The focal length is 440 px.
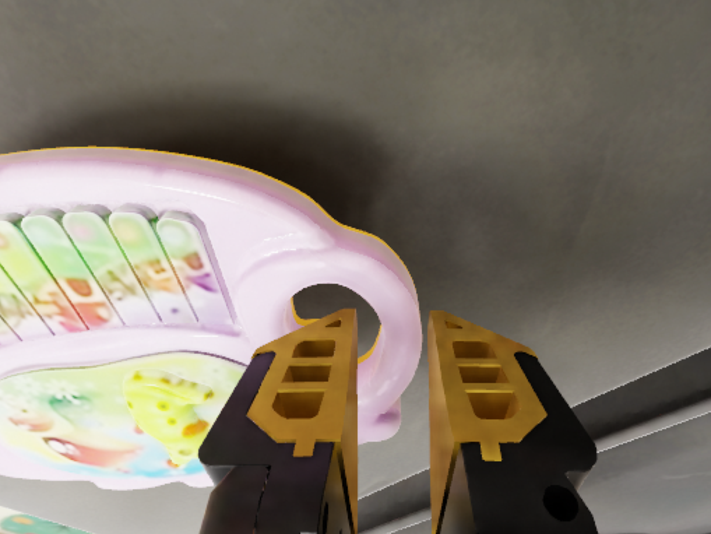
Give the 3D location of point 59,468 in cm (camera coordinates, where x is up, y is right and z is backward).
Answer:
(-8.0, -11.7, -18.4)

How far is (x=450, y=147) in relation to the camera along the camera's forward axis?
0.564 feet

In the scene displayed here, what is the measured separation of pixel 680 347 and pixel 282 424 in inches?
9.93

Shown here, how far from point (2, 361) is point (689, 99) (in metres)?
0.257

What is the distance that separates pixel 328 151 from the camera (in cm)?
17.6

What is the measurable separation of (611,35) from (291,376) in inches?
5.92

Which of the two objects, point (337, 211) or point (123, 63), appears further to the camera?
point (337, 211)

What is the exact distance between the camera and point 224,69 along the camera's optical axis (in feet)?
0.519

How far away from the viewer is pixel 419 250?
20.5 cm

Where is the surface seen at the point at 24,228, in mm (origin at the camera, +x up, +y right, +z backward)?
(10, -89, -126)

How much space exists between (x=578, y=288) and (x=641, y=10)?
0.124m

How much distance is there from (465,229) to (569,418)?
0.119m

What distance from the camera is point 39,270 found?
0.438 feet

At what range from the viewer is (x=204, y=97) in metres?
0.165

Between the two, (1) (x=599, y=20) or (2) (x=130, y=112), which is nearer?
(1) (x=599, y=20)

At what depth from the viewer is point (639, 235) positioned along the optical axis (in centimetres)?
19.4

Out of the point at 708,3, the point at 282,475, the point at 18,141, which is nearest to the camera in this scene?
the point at 282,475

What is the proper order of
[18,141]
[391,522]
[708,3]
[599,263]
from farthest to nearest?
[391,522] → [599,263] → [18,141] → [708,3]

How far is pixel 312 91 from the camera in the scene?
6.35 inches

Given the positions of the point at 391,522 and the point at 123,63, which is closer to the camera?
the point at 123,63

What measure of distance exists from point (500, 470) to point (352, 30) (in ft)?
0.451

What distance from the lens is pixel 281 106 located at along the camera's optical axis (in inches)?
6.51

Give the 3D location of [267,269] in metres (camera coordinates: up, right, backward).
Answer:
(-0.001, -0.025, -0.129)
